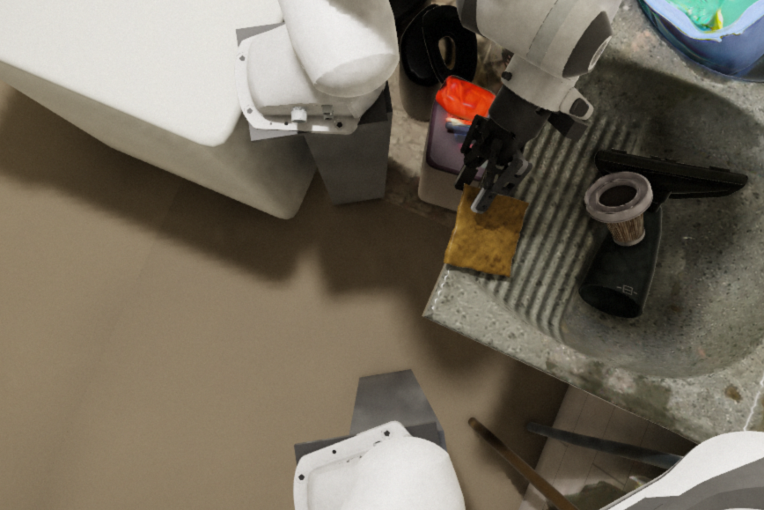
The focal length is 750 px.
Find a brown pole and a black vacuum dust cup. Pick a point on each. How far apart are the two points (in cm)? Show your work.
Brown pole: pixel (551, 490), depth ≈ 142.9 cm
Black vacuum dust cup: pixel (613, 274), depth ≈ 119.1 cm
Difference across the image ≈ 42.8 cm
Depth difference = 142.9 - 119.1 = 23.8 cm
Distance = sqrt(difference across the image^2 + depth difference^2) = sqrt(42.8^2 + 23.8^2) = 49.0 cm
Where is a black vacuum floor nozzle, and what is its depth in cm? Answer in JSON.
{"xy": [696, 180], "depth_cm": 121.3}
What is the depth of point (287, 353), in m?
2.023
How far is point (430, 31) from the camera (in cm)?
178.6
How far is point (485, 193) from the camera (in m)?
1.027
